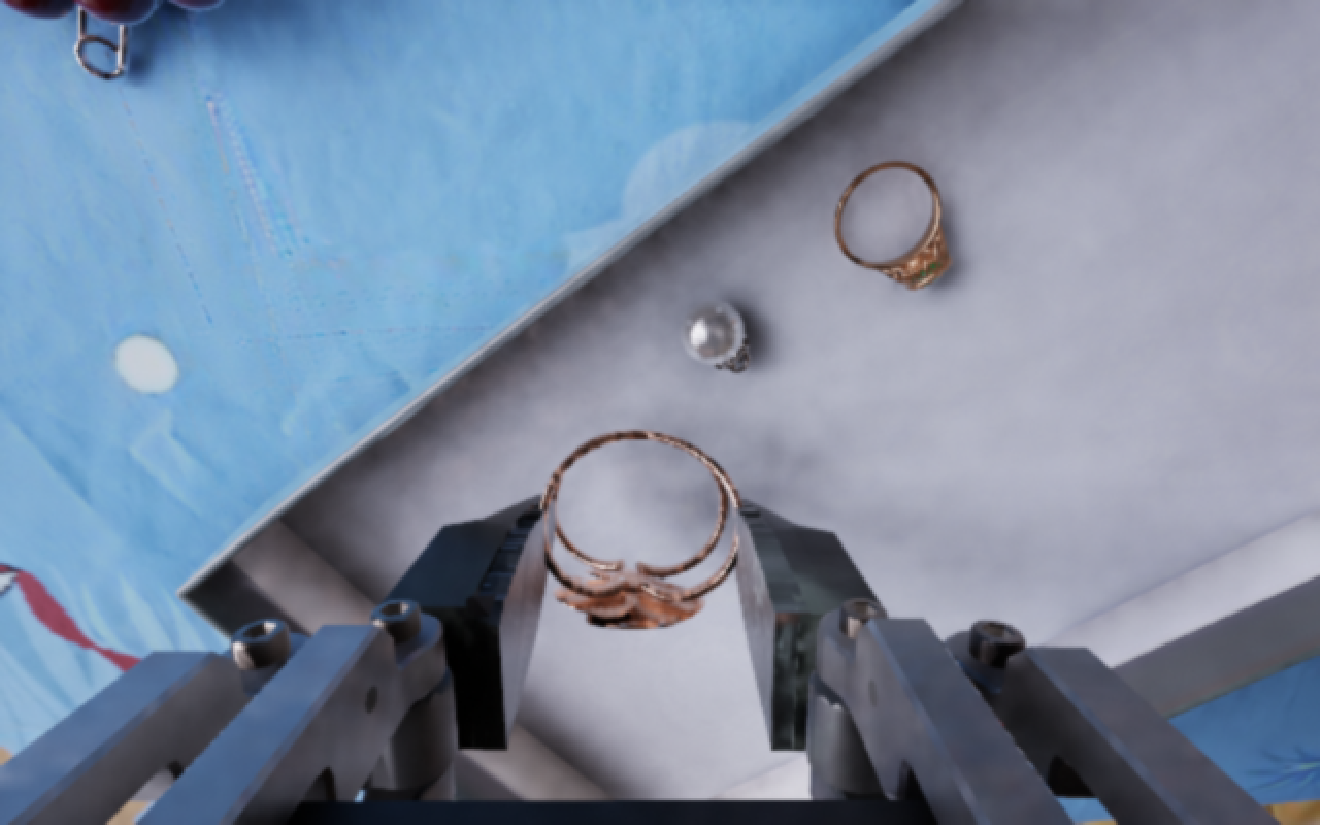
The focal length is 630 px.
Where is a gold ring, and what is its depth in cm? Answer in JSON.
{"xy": [927, 260], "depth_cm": 13.3}
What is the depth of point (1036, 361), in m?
0.151
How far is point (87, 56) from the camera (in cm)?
11.8
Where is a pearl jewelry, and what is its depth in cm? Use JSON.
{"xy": [724, 333], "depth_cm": 13.1}
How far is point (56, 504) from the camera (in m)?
0.160
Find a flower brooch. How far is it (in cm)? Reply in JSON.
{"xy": [122, 62], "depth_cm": 11.6}
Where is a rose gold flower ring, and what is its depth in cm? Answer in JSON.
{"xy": [646, 607], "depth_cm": 12.5}
